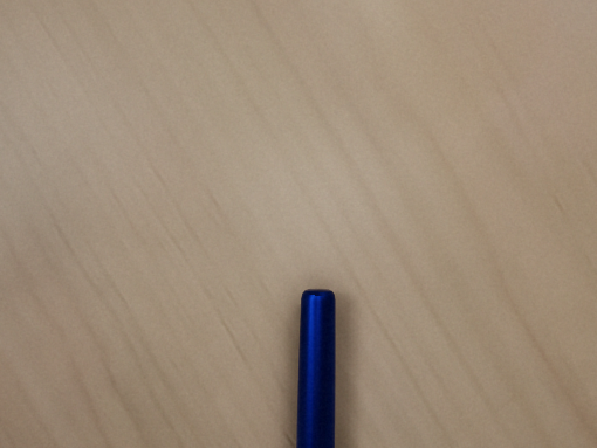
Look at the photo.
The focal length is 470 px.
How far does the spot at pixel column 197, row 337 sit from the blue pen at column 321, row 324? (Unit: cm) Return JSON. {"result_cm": 4.2}
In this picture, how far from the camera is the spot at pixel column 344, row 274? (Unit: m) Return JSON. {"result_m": 0.151}
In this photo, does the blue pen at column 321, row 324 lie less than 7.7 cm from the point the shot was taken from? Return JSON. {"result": false}
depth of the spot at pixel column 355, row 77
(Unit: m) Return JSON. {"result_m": 0.154}
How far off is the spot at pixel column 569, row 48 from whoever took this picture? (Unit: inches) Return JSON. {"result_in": 6.1}
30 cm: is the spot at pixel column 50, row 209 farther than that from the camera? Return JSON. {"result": false}
